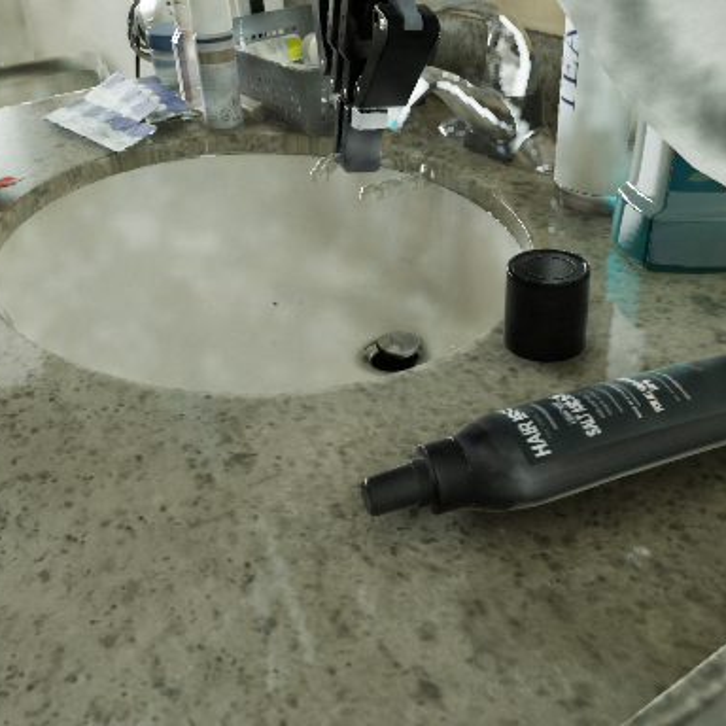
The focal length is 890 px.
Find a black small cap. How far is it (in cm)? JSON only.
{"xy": [530, 305], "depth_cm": 43.1}
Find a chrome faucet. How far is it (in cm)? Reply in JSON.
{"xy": [484, 129], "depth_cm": 67.6}
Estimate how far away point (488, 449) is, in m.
0.342
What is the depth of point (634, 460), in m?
0.341
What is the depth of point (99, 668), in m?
0.305
